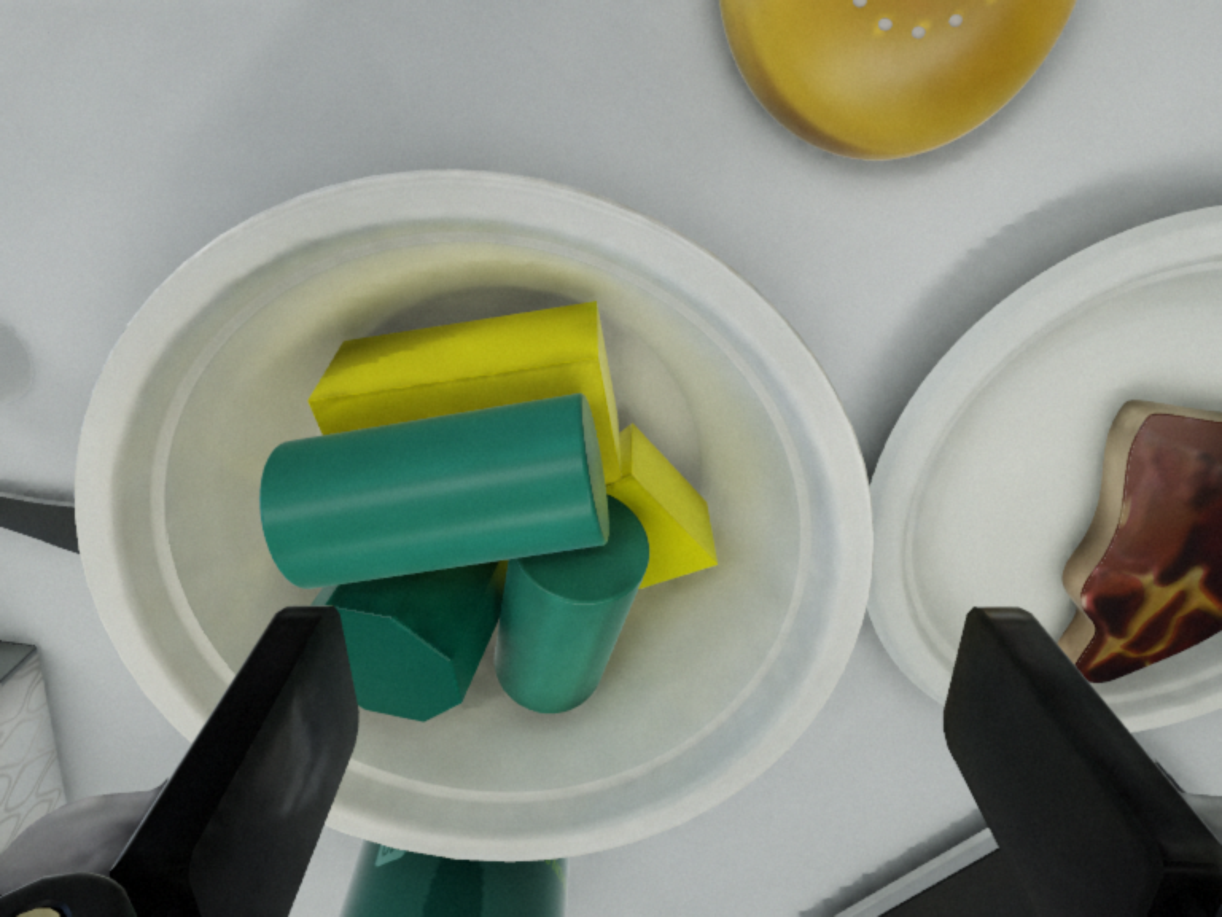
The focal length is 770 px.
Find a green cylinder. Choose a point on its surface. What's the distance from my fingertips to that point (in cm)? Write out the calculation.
Where the fingertips would meet: pixel (647, 616), depth ≈ 10.8 cm
Green cylinder: pixel (470, 495), depth ≈ 13.5 cm
Forward = object depth − fingertip depth = 13.5 − 10.8 = 2.7 cm
Right of the fingertips ≈ -3.0 cm
Down from the fingertips ≈ -1.5 cm
Total distance = √(forward² + right² + down²) = √(2.7² + (-3.0)² + (-1.5)²) = 4.3 cm
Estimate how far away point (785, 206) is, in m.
0.179
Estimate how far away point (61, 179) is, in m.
0.176
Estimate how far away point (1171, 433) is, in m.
0.188
